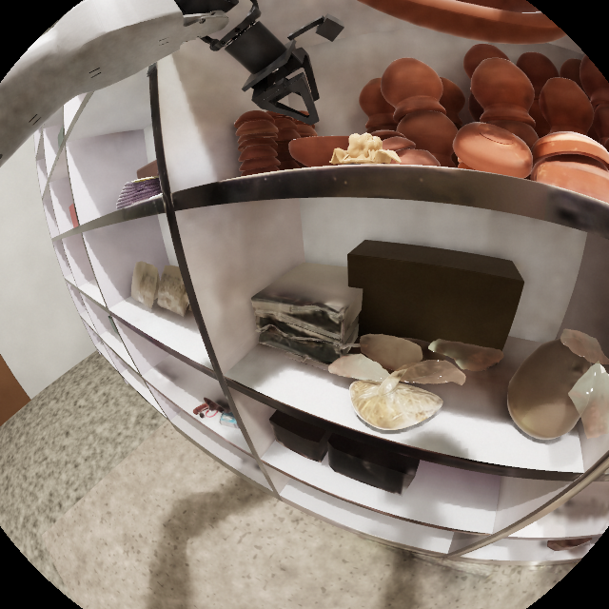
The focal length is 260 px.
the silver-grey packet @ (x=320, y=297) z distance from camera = 45.1 cm
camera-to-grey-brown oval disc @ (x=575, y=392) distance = 18.0 cm
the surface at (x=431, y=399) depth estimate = 32.1 cm
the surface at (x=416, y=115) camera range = 23.6 cm
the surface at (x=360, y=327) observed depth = 50.5 cm
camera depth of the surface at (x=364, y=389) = 34.6 cm
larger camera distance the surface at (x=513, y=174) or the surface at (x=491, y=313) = the surface at (x=491, y=313)
